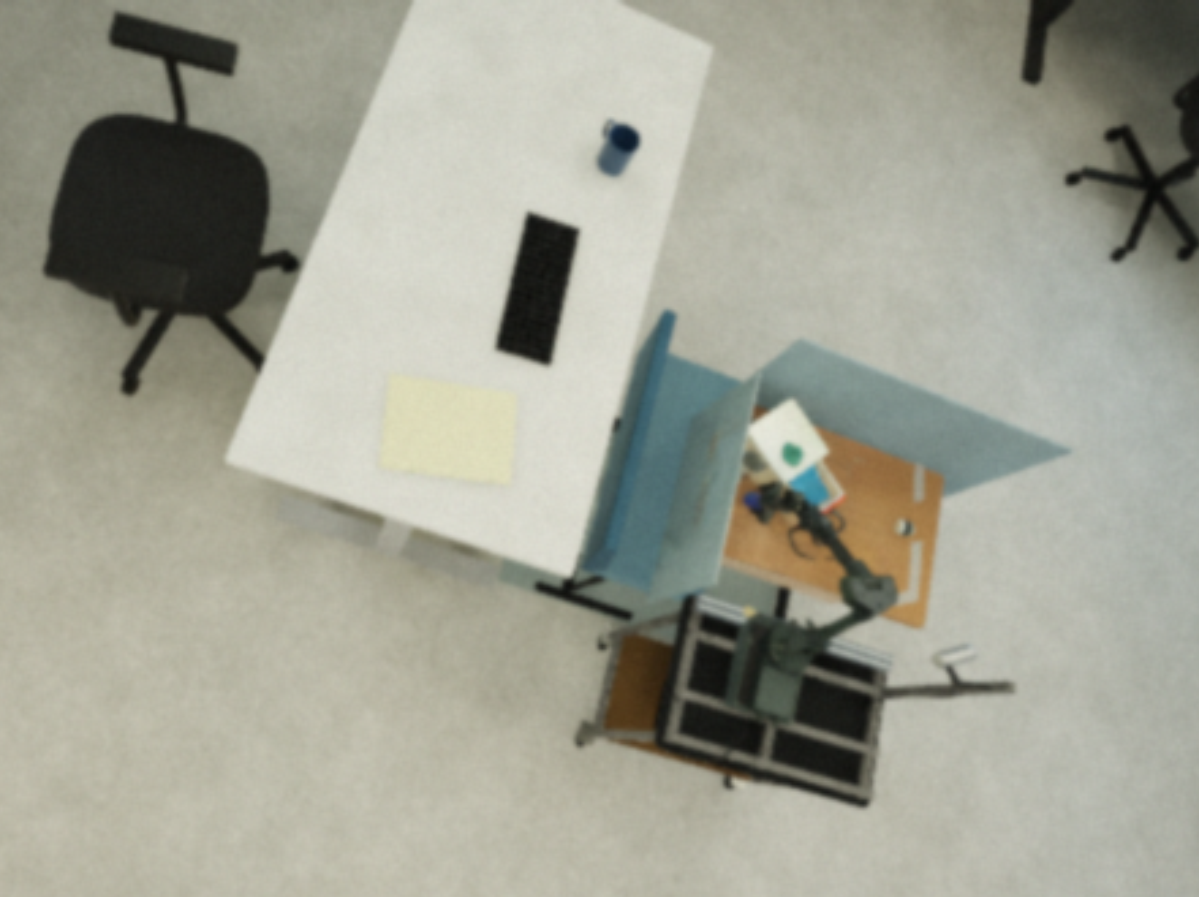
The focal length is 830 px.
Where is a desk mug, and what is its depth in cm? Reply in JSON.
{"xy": [613, 150], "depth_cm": 193.1}
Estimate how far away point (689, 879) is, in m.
2.400
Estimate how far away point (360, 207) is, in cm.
183.4
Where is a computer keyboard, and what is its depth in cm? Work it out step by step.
Position in the image: (523, 322)
Edge pixels: (511, 283), (565, 295)
Span in the image = sqrt((565 - 511)^2 + (295 - 283)^2) = 55 px
Real span: about 12.6 cm
Distance = focal length * real span / span in the image = 830 * 12.6 / 55 = 190.1 cm
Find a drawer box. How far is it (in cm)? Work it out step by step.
Position in the image: (800, 430)
Edge pixels: (759, 418), (797, 475)
Span in the image = sqrt((797 - 759)^2 + (475 - 418)^2) = 69 px
Real span: about 15.4 cm
Distance = focal length * real span / span in the image = 830 * 15.4 / 69 = 185.2 cm
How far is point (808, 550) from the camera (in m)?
1.959
